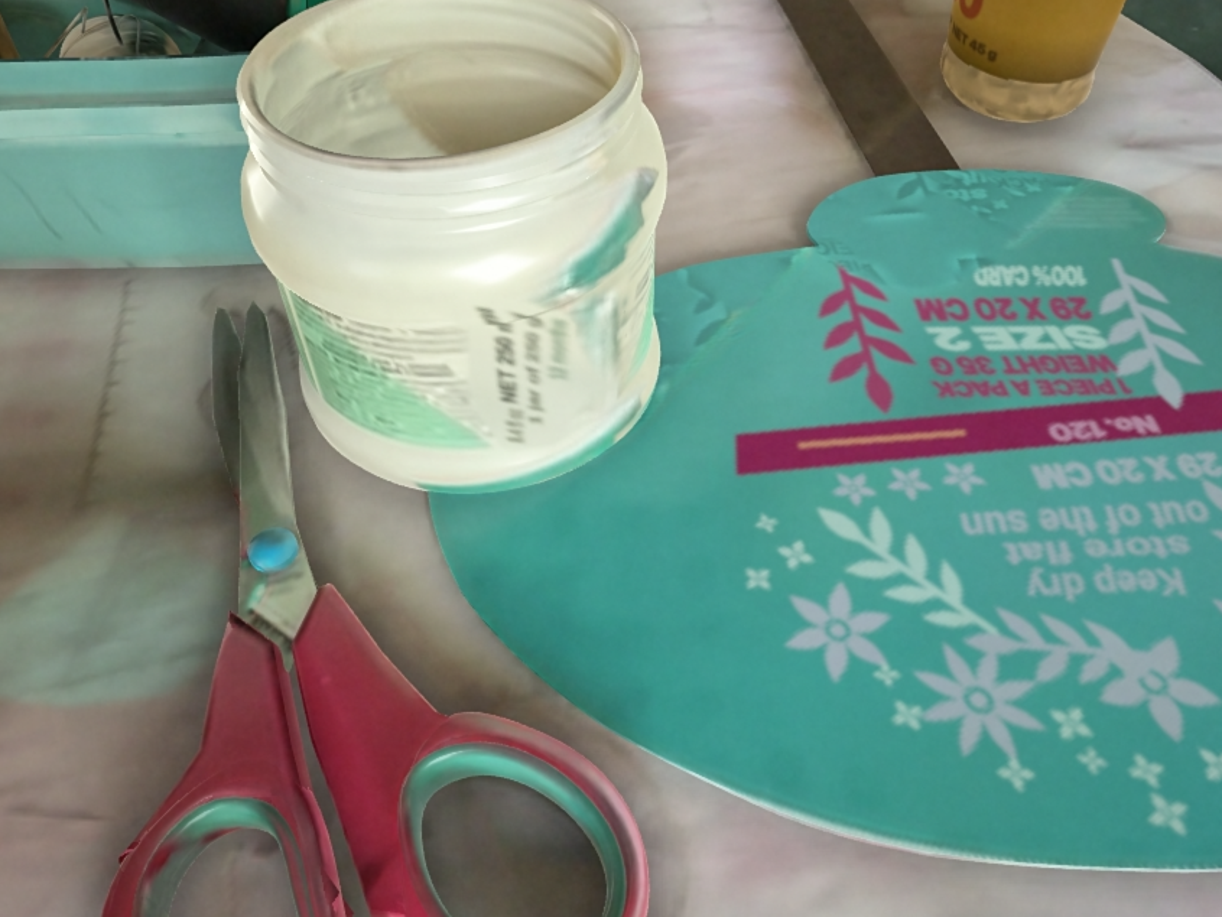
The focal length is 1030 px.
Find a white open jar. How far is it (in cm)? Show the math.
Location: (503, 363)
Endpoints: (252, 243), (653, 243)
Size in the image = 653 - 252 = 401 px
True size ≈ 8.0 cm
Depth = focal length * true size / size in the image = 1030 * 8.0 / 401 = 20.5 cm
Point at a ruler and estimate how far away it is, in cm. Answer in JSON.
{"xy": [841, 57], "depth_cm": 37.3}
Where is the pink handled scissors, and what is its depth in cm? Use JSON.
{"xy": [253, 742], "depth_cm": 18.5}
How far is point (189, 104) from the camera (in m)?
0.251
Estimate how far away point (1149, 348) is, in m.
0.265
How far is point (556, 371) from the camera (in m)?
0.216
